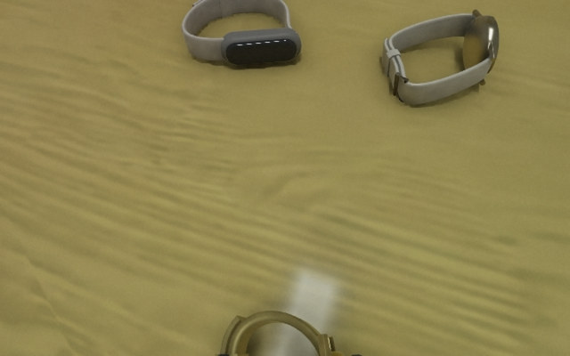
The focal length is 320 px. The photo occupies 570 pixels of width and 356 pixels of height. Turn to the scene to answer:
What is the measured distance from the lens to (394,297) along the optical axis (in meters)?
0.136

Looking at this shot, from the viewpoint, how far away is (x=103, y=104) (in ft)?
0.629

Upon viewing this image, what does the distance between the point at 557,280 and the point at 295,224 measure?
0.115 meters

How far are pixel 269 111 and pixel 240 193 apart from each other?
55 millimetres

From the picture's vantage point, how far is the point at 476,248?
0.146m

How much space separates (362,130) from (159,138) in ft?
0.369

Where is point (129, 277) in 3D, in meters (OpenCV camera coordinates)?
(-0.068, 0.043, 0.141)

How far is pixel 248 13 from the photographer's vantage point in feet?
0.770

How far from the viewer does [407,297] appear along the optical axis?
13.6 centimetres

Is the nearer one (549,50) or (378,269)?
(378,269)

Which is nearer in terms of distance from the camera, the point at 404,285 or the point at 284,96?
the point at 404,285

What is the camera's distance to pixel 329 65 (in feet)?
0.679

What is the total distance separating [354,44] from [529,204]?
0.138m

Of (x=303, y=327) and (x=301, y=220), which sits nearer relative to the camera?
(x=303, y=327)

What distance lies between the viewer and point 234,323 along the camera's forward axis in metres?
0.098

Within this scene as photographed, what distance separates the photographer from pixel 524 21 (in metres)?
0.227

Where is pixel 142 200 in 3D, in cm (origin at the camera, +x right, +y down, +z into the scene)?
(-7.0, 1.1, 16.0)
